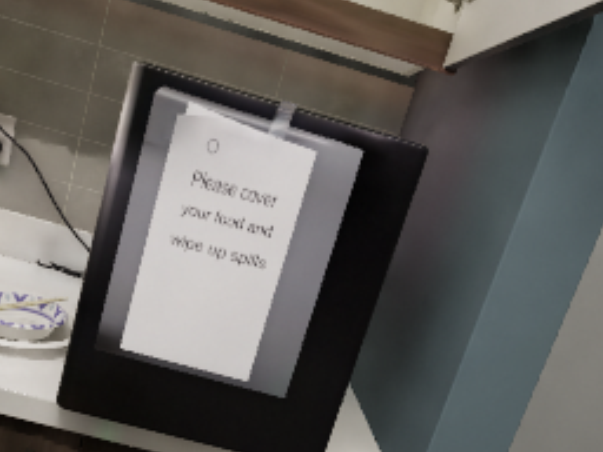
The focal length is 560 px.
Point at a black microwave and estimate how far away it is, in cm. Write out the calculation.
Location: (173, 328)
Opposite edges: (196, 442), (281, 104)
Apparent size = sqrt((281 - 196)**2 + (442 - 104)**2) = 349 px
Actual size ~ 43.7 cm
Distance from the camera = focal length * actual size / apparent size = 560 * 43.7 / 349 = 70.1 cm
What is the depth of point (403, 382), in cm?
85.2
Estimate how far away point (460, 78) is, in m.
0.970
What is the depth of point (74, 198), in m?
1.292
